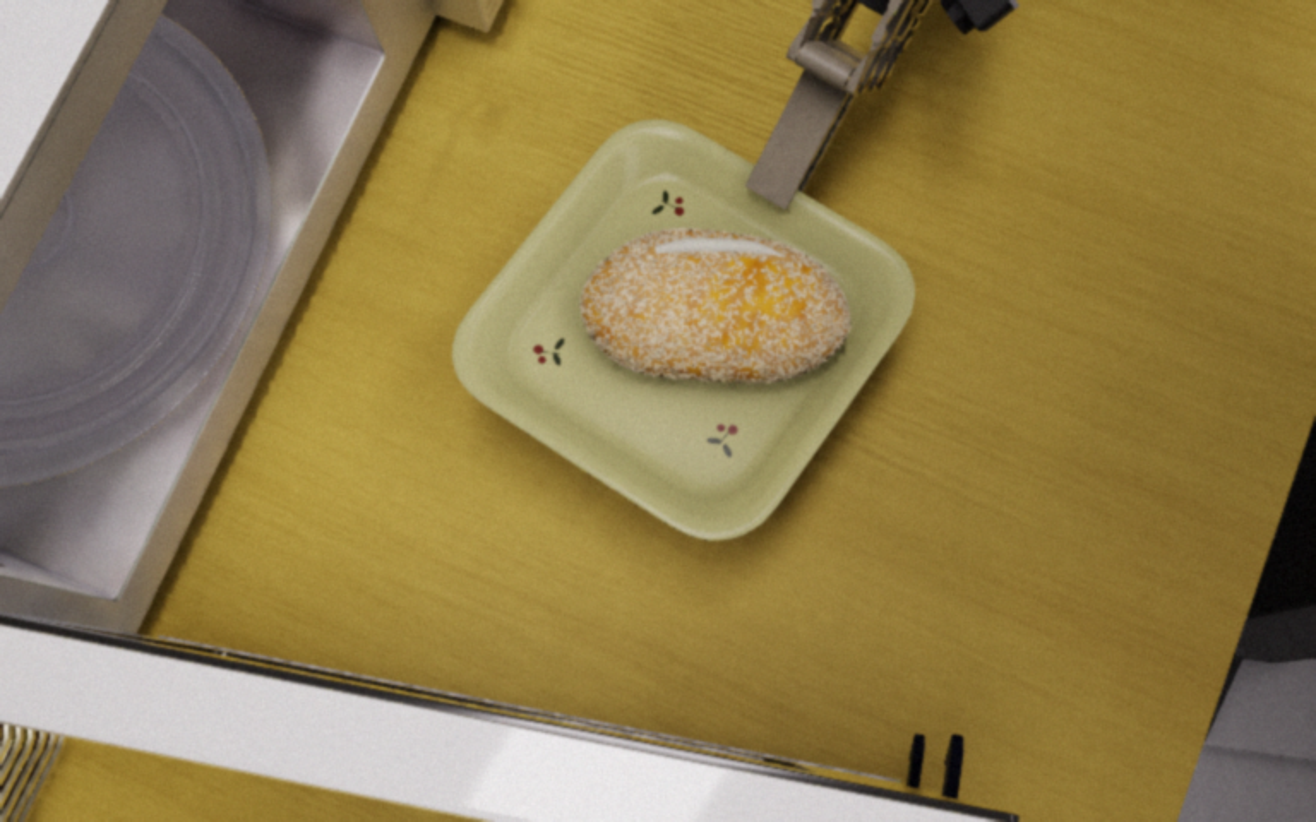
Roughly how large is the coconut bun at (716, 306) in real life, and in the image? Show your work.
Physical size ≈ 11.1 cm
Edge pixels: (581, 295), (851, 317)
Apparent size = √((851 − 581)² + (317 − 295)²) = 271 px
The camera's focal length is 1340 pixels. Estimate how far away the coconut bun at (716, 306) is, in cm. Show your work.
Depth = focal length × physical size ÷ apparent size = 1340 × 11.1 ÷ 271 = 54.9 cm
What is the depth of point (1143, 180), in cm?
65.7
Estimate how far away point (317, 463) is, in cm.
63.9
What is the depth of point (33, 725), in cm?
36.9
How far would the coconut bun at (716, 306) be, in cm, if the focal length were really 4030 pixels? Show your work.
Depth = focal length × physical size ÷ apparent size = 4030 × 11.1 ÷ 271 = 165.1 cm
